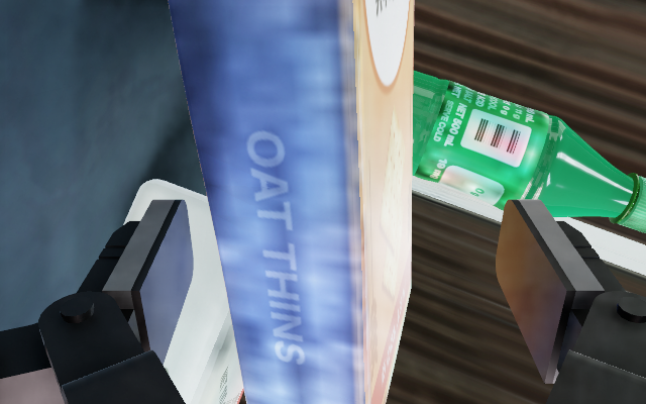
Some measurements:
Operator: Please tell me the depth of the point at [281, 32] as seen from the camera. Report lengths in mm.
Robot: 120 mm
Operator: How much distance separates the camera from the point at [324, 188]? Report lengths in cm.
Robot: 13.6 cm
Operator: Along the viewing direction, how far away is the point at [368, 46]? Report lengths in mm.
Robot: 130 mm
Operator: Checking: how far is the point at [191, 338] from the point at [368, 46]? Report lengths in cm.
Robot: 10.0 cm
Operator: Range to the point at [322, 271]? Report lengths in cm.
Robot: 14.7 cm
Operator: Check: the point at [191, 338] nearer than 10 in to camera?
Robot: yes
